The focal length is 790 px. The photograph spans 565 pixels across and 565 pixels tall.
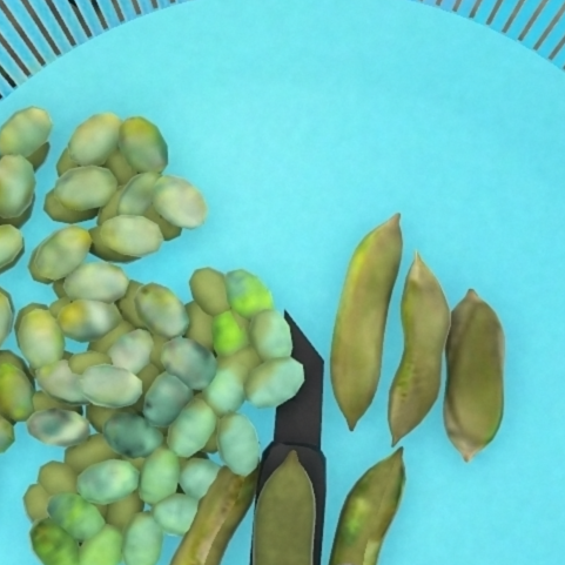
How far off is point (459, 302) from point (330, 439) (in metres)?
0.04

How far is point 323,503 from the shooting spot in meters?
0.17

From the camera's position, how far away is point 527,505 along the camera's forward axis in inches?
7.22

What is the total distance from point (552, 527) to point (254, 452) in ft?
0.24

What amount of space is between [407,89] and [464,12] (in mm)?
21

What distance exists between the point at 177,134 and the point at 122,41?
2.3 centimetres

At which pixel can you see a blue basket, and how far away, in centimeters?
[301, 168], 19.0 centimeters

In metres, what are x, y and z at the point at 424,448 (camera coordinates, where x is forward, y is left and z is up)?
(0.184, -0.034, -0.039)

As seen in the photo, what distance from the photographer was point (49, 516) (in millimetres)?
171

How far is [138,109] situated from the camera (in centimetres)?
18.9

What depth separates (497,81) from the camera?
0.19m

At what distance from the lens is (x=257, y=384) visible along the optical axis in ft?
0.56

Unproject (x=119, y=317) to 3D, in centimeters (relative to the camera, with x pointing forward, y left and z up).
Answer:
(17.8, 3.7, -0.8)

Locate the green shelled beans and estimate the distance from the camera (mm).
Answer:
[134, 197], 177 mm

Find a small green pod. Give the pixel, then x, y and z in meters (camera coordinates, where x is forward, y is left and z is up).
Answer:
(472, 358), at (0.176, -0.042, -0.017)

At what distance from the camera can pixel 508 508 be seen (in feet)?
0.60

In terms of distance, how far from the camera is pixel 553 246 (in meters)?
0.19
